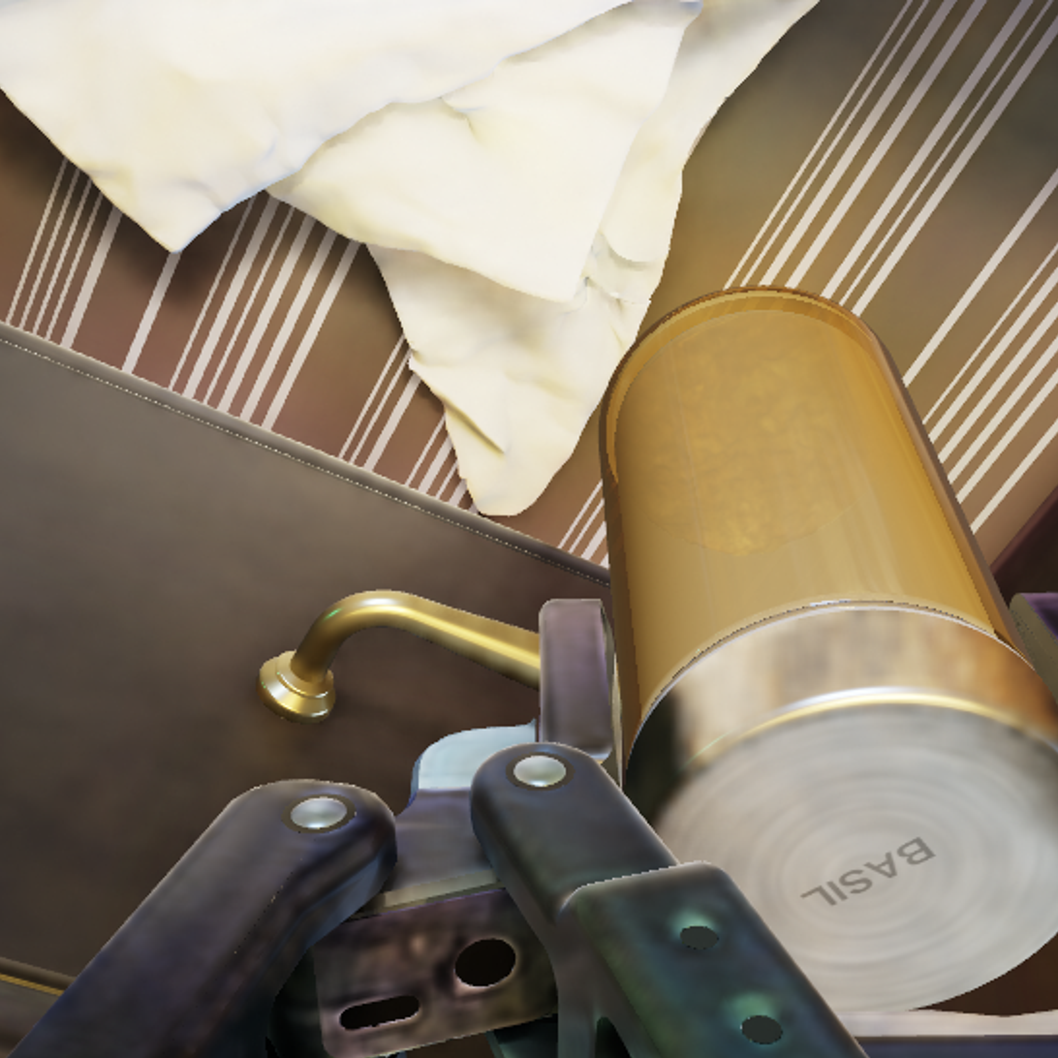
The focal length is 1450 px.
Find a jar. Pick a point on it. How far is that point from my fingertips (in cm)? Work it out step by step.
Where the fingertips would meet: pixel (799, 659), depth ≈ 17.0 cm
Jar: pixel (714, 475), depth ≈ 16.2 cm
Ahead = object depth − fingertip depth = 16.2 − 17.0 = -0.8 cm
Right of the fingertips ≈ -1.1 cm
Down from the fingertips ≈ -2.1 cm
Distance = √(ahead² + right² + down²) = √((-0.8)² + (-1.1)² + (-2.1)²) = 2.5 cm
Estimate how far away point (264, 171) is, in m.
0.434
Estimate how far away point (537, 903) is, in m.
0.107
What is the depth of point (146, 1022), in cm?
9.3
